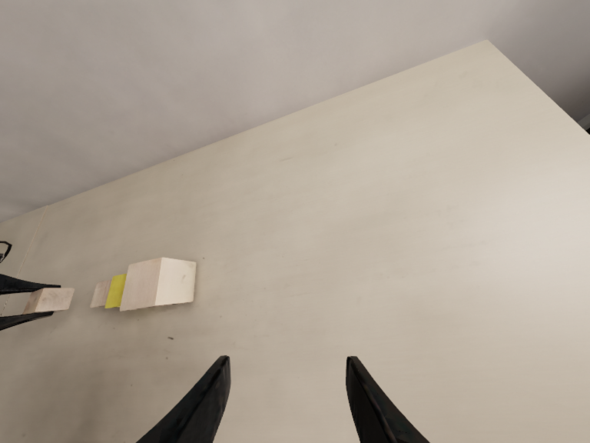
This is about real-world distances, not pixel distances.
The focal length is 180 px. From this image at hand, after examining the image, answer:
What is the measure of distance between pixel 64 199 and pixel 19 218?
0.24m

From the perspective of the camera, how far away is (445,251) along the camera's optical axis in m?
0.27

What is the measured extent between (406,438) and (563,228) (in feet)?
1.25

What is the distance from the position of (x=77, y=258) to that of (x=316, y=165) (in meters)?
0.72

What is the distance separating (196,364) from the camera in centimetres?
31.7

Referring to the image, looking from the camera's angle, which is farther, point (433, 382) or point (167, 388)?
point (167, 388)

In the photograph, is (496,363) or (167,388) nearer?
(496,363)

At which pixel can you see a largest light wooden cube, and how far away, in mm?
(164, 272), 315 mm

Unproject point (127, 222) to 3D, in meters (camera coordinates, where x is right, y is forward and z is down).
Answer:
(-0.476, 0.501, 0.003)

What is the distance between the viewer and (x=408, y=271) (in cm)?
27.5

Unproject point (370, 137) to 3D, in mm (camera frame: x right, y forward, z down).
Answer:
(160, 374, -178)

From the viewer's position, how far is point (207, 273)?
37.3 centimetres

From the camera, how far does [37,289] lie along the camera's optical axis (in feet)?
1.03

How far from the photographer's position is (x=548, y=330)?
21.5cm

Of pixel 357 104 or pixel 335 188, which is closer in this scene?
pixel 335 188

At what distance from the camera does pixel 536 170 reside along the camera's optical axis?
272 mm

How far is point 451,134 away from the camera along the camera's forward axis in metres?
0.33

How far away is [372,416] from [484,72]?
58.0 centimetres
